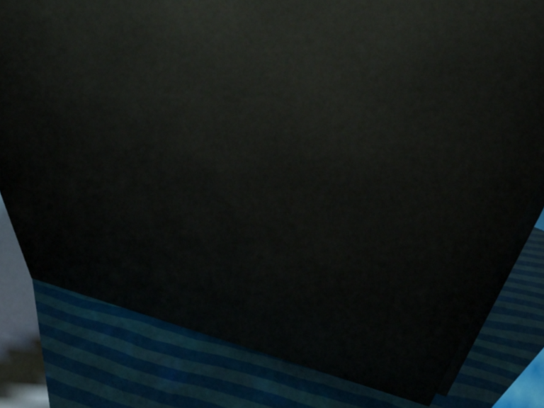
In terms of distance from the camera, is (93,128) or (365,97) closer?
(365,97)

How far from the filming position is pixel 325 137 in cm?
141.5

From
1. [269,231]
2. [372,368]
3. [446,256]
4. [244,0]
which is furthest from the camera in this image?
[372,368]

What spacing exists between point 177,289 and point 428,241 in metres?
1.475

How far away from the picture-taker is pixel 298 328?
1956 mm

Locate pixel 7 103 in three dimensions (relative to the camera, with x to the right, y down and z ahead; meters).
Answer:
(-1.519, -0.581, 1.819)

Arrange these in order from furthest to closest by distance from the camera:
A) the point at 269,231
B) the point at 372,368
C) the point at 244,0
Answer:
the point at 372,368
the point at 269,231
the point at 244,0

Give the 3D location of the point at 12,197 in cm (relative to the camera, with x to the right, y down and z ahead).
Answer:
(-178.6, -4.6, 218.2)

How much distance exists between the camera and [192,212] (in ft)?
5.883

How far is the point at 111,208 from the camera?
1.957m

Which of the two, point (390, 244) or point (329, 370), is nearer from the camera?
point (390, 244)

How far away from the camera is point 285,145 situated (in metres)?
1.478

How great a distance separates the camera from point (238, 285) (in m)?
1.939

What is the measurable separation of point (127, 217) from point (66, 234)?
0.593 meters

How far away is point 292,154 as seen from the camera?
1.489 metres

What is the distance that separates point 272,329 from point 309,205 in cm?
88.7

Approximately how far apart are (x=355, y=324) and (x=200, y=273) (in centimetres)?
92.5

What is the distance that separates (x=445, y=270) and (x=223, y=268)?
1.116 metres

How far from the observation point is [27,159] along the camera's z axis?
1.978 meters

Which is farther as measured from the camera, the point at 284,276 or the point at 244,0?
the point at 284,276

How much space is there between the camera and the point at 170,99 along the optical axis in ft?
5.021

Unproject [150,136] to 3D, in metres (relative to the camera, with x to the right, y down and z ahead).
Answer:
(-0.615, -0.343, 1.651)

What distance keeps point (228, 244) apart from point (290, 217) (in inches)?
16.08
